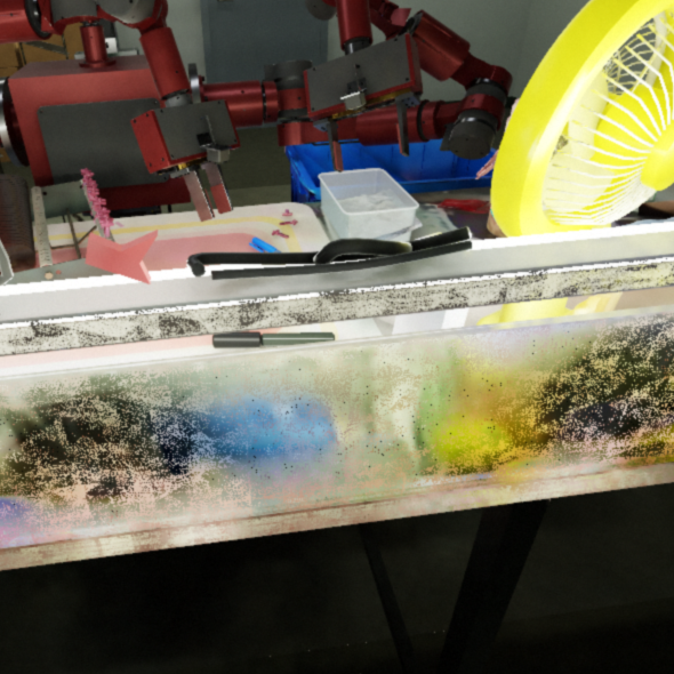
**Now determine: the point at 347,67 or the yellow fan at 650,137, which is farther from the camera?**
point at 347,67

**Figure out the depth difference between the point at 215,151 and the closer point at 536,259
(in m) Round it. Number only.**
0.32

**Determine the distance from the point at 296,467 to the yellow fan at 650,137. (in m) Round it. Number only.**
0.38

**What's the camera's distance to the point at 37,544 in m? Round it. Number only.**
0.40

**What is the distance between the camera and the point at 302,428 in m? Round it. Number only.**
0.39

